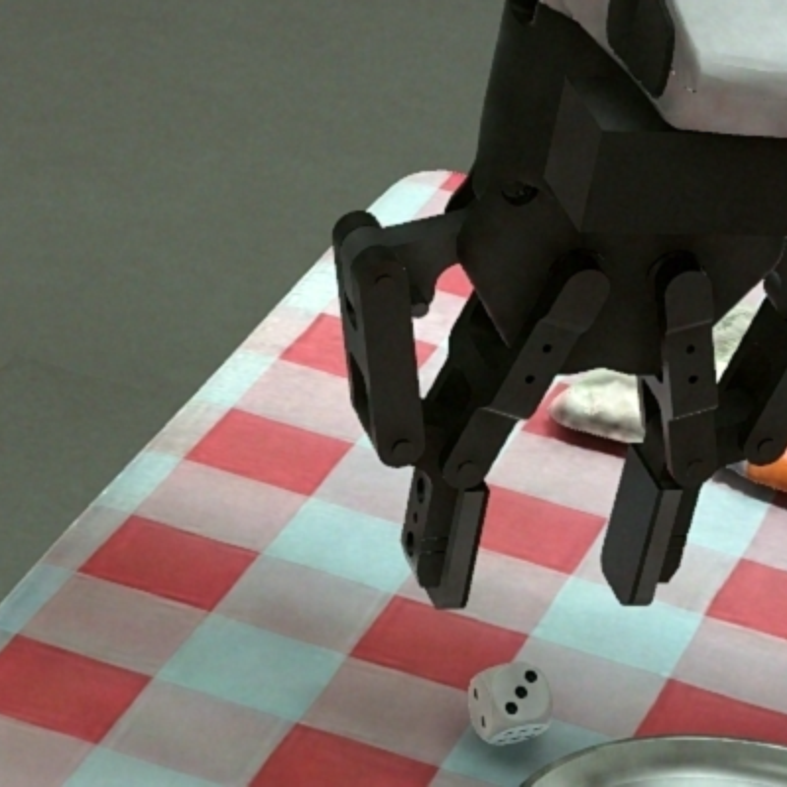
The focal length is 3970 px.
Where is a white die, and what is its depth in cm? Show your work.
Location: (518, 709)
Edges: (470, 712), (550, 692)
Span in the image = √((550 - 470)² + (712 - 692)²) = 82 px
Physical span ≈ 2.3 cm
Depth = focal length × physical span / span in the image = 3970 × 2.3 / 82 = 111.4 cm
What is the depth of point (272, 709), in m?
1.057
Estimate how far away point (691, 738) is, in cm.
104.7
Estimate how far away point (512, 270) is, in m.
0.942
